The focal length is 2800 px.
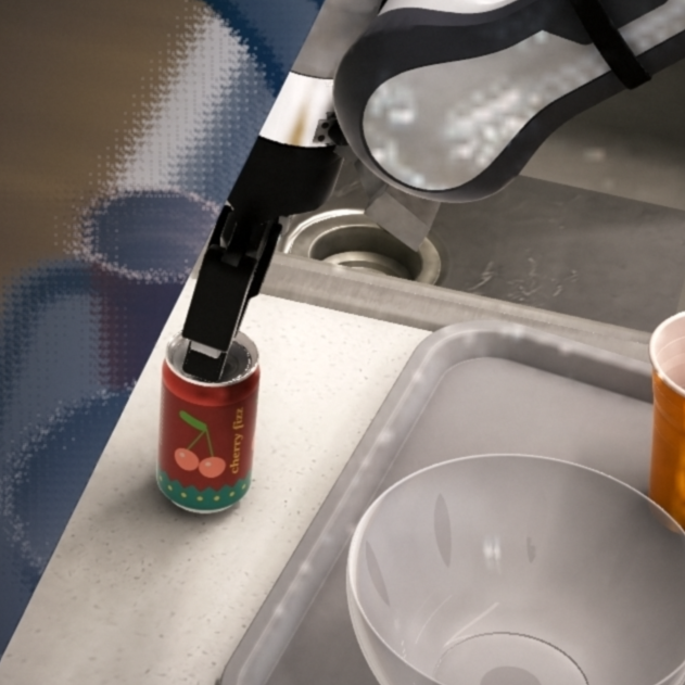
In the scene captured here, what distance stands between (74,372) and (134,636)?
809 mm

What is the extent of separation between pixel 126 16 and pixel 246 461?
905 mm

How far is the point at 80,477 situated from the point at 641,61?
536 mm

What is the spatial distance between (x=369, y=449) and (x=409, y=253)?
43.3 centimetres

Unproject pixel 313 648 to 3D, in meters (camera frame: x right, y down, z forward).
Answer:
(-0.017, 0.173, 1.579)

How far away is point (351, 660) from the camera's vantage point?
157.4cm

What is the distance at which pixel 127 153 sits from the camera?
0.792 meters

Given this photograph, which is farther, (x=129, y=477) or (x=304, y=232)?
(x=304, y=232)

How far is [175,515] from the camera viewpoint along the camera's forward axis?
1.659 m

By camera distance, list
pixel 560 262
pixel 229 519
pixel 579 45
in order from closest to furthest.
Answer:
pixel 579 45 < pixel 229 519 < pixel 560 262

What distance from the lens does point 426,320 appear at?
1.814 meters

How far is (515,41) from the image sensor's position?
129.2 centimetres

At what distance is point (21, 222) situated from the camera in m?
0.696

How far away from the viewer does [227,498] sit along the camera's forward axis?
165.2 cm

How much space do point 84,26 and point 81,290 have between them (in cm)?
9.0

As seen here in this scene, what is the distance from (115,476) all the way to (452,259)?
0.475 m

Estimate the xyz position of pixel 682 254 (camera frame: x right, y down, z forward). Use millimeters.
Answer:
(255, -66, 2098)

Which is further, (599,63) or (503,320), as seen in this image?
(503,320)

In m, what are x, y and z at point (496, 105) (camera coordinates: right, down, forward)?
(0.072, -0.110, 1.306)

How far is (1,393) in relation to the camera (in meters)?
0.714

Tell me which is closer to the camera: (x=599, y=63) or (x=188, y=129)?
(x=188, y=129)

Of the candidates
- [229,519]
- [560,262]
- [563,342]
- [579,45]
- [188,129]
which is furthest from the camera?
[560,262]

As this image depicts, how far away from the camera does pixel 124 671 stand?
5.111 feet
